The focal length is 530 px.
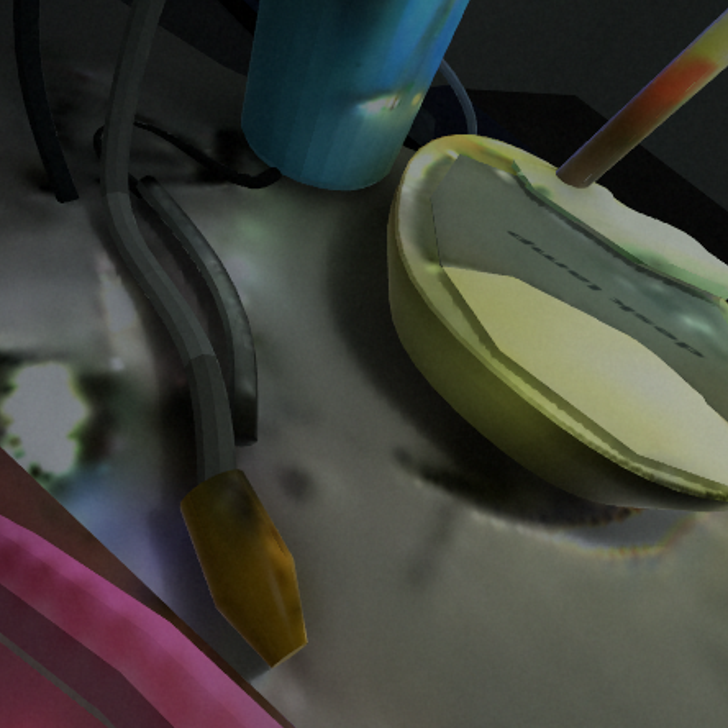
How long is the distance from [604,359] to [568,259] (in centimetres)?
4.9

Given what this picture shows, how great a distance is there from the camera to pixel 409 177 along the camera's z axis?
0.623 feet

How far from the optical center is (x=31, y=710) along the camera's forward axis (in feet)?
0.33

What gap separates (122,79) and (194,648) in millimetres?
186

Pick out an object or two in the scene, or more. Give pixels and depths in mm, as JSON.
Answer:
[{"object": "yellow round shell", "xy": [559, 299], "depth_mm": 173}]

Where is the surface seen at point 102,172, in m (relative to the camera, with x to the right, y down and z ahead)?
(-0.089, -0.069, 0.164)

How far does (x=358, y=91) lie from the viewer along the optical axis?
0.18 meters

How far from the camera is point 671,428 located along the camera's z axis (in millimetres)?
147

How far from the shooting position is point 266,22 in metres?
0.18

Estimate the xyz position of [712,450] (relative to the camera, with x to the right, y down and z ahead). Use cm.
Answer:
(9.0, 1.8, 15.0)

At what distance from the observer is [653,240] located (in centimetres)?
20.1

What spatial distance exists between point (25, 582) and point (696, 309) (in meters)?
0.22

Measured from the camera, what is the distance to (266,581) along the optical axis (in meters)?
0.11

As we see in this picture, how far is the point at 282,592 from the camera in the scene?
11.2 cm
